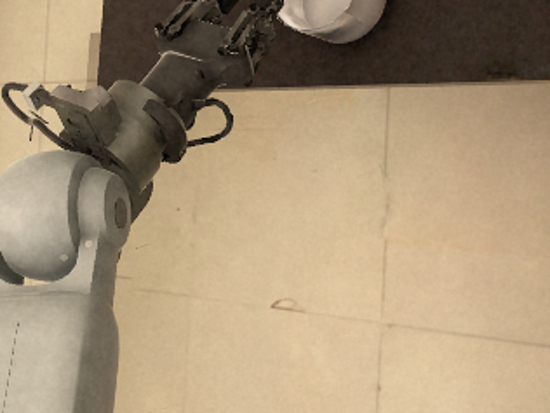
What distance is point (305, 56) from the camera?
2.455 ft

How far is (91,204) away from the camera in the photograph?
0.53 m

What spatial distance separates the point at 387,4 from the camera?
2.327 feet

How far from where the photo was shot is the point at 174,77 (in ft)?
1.98

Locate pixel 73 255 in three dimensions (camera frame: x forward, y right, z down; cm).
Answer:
(53.2, -13.6, 3.3)

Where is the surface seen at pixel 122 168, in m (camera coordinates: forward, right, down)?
(0.568, -0.110, -0.028)

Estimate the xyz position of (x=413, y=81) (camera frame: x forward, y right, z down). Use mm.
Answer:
(697, 121, -110)

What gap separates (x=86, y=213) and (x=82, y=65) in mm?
1413

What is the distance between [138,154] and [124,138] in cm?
1.5

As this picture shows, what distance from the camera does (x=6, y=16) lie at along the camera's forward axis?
6.543ft

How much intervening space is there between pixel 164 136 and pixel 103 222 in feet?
0.30

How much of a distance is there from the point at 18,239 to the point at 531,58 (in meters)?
0.42

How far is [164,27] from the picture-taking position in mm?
646

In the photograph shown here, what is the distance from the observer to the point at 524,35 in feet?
2.14

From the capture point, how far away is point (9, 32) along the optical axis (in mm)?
1986

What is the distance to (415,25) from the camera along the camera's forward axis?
0.70 m

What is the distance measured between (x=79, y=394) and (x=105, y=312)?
0.06 m

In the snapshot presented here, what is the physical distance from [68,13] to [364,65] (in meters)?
1.35
